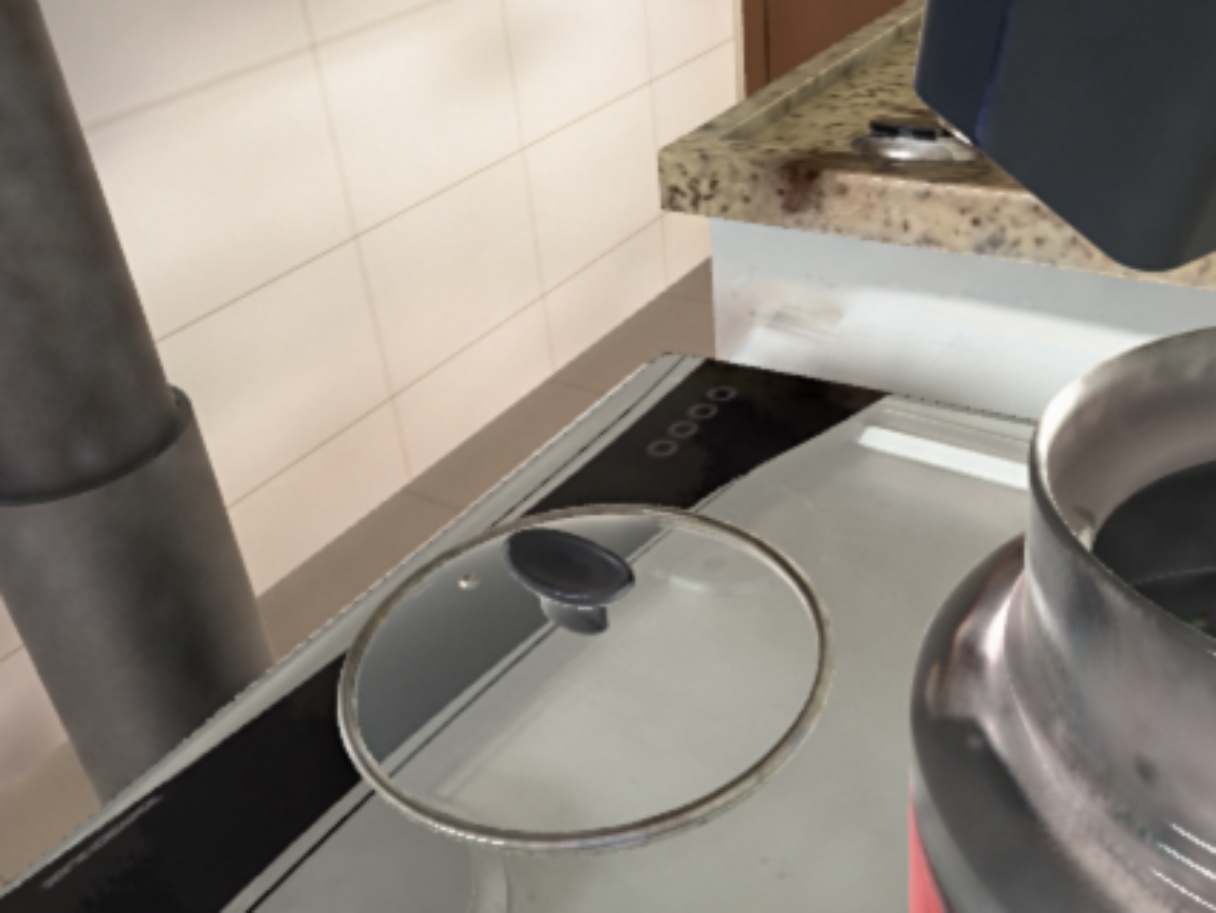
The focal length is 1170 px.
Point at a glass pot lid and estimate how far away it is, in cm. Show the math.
Location: (525, 711)
Edge pixels: (343, 742), (829, 620)
Apparent size = sqrt((829 - 343)^2 + (742 - 620)^2) = 501 px
Actual size: about 19.8 cm
Depth = focal length * actual size / apparent size = 1170 * 19.8 / 501 = 46.2 cm
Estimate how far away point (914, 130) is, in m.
0.701
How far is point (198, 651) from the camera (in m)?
0.794
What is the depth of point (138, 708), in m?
0.789
